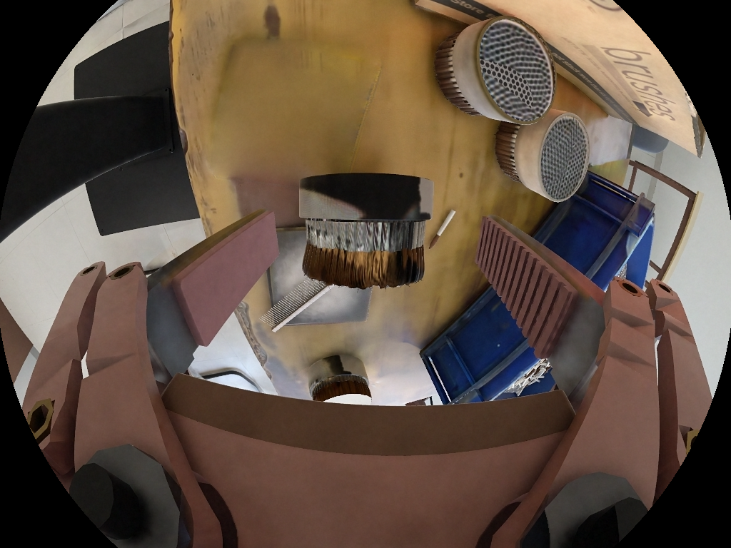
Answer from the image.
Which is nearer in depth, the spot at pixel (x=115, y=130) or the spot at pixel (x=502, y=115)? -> the spot at pixel (x=502, y=115)
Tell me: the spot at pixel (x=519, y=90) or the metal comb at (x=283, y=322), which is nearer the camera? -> the spot at pixel (x=519, y=90)
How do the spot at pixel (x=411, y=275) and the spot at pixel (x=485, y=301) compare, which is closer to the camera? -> the spot at pixel (x=411, y=275)
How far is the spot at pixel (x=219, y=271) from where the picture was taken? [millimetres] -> roughly 59 millimetres
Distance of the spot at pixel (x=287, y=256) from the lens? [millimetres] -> roughly 216 millimetres
